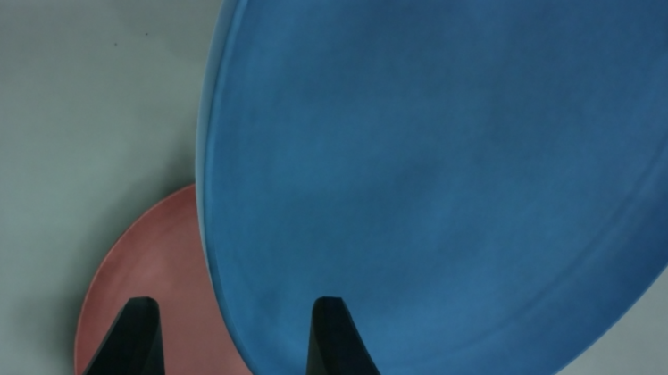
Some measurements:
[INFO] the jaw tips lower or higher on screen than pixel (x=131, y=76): lower
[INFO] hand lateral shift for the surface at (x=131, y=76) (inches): left by 2.7
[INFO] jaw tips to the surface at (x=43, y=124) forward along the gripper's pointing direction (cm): 27.5
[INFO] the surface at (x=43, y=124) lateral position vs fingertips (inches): left by 4.6
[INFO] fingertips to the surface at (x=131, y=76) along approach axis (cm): 29.8
